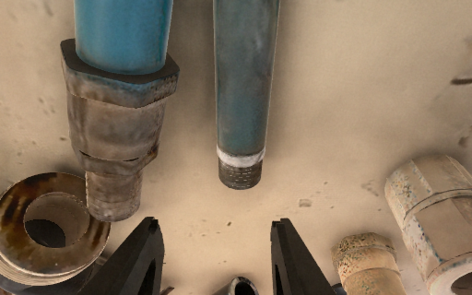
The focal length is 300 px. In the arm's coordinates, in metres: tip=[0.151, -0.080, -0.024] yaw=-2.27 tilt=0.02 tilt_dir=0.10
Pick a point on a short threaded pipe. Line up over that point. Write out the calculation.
Short threaded pipe: pixel (248, 113)
Where the gripper would land: (222, 160)
Offset right in the image ≈ 0.010 m
Offset up in the image ≈ 0.028 m
Image right, in the arm's axes = (cos(yaw), sin(yaw)) = (cos(-2.27), sin(-2.27)) = (-0.644, -0.765)
Image up, in the arm's axes = (-sin(yaw), cos(yaw)) = (0.765, -0.644)
Move = offset right × image right + offset up × image up = 0.010 × (-0.644, -0.765) + 0.028 × (0.765, -0.644) = (0.015, -0.026) m
New position = tip + move = (0.151, -0.080) + (0.015, -0.026) = (0.166, -0.106) m
Length of the move = √(0.015² + (-0.026)²) = 0.030 m
Lined up already (within 0.02 m)? 0.030 ≥ 0.02, so no
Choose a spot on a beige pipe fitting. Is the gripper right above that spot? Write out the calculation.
Beige pipe fitting: pixel (423, 181)
Where the gripper would land: (222, 160)
Offset right in the image ≈ 0.091 m
Offset up in the image ≈ -0.011 m
Image right, in the arm's axes = (cos(yaw), sin(yaw)) = (cos(-2.27), sin(-2.27)) = (-0.644, -0.765)
Image up, in the arm's axes = (-sin(yaw), cos(yaw)) = (0.765, -0.644)
Move = offset right × image right + offset up × image up = 0.091 × (-0.644, -0.765) + (-0.011) × (0.765, -0.644) = (-0.067, -0.063) m
New position = tip + move = (0.151, -0.080) + (-0.067, -0.063) = (0.084, -0.143) m
Length of the move = √((-0.067)² + (-0.063)²) = 0.092 m
Lined up (within 0.02 m)? 0.092 ≥ 0.02, so no
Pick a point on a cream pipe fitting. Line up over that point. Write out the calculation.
Cream pipe fitting: pixel (365, 268)
Where the gripper would land: (222, 160)
Offset right in the image ≈ 0.080 m
Offset up in the image ≈ -0.075 m
Image right, in the arm's axes = (cos(yaw), sin(yaw)) = (cos(-2.27), sin(-2.27)) = (-0.644, -0.765)
Image up, in the arm's axes = (-sin(yaw), cos(yaw)) = (0.765, -0.644)
Move = offset right × image right + offset up × image up = 0.080 × (-0.644, -0.765) + (-0.075) × (0.765, -0.644) = (-0.109, -0.013) m
New position = tip + move = (0.151, -0.080) + (-0.109, -0.013) = (0.042, -0.093) m
Length of the move = √((-0.109)² + (-0.013)²) = 0.110 m
Lined up already (within 0.02 m)? 0.110 ≥ 0.02, so no
